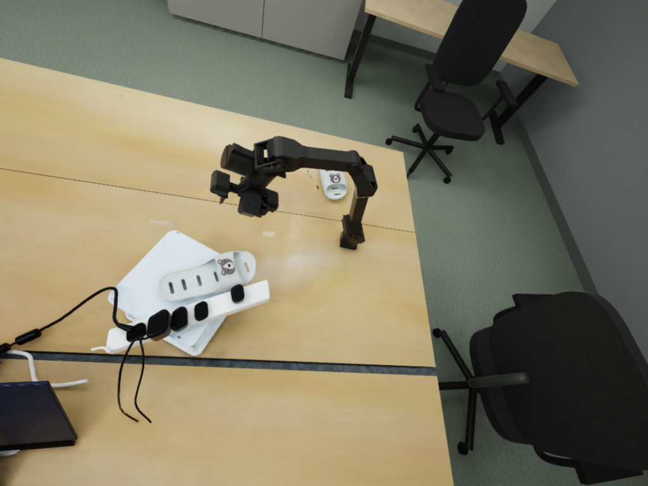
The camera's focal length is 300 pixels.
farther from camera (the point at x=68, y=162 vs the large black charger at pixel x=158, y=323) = the point at x=68, y=162
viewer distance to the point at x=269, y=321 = 0.953m
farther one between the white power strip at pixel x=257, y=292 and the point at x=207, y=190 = the point at x=207, y=190
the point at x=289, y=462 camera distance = 0.796m
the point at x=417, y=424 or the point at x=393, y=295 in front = the point at x=417, y=424
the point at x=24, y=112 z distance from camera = 1.082m
